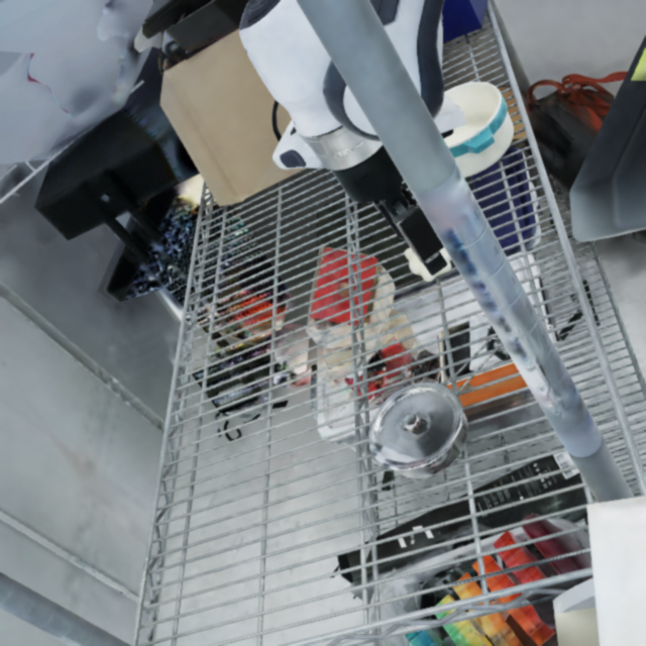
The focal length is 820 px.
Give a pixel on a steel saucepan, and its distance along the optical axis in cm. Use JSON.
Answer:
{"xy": [439, 464], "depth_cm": 77.7}

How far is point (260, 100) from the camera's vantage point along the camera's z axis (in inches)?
48.17

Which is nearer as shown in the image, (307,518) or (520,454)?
(520,454)

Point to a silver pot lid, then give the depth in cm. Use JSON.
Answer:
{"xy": [399, 442], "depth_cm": 79.8}

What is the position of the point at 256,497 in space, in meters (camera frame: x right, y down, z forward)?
(-0.153, 0.403, 1.901)

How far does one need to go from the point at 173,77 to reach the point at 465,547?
0.835m

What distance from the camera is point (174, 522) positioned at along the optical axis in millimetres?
1985

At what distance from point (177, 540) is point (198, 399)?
1.380ft

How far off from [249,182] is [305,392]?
33.85 inches

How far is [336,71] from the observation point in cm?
66.0

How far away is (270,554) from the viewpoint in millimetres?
834

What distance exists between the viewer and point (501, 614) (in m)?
1.102

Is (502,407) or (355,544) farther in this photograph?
(355,544)

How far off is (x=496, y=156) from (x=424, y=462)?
1.449ft

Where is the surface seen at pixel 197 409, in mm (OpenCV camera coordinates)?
(-337, 232, 2206)

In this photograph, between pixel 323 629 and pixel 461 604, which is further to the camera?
pixel 323 629

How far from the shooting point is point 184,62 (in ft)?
4.010

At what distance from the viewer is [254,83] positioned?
3.986 feet

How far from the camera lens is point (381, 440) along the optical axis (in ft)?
2.666
